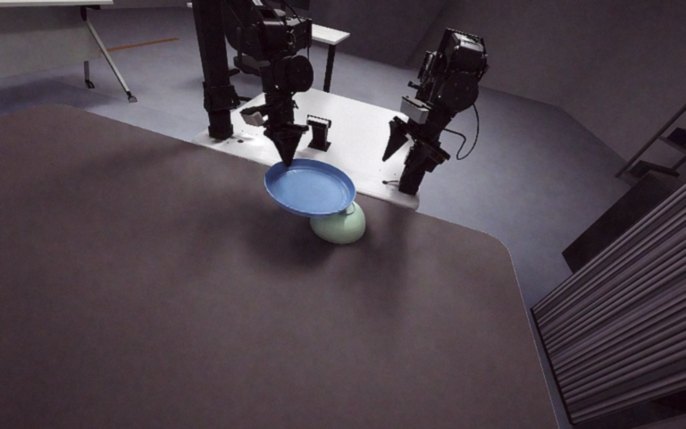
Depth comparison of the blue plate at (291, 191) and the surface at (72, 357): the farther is the blue plate at (291, 191).
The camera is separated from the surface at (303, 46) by 127.1 cm.
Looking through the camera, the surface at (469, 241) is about 70.4 cm away.
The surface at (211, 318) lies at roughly 43.8 cm from the camera.
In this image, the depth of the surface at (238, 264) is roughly 52.2 cm.
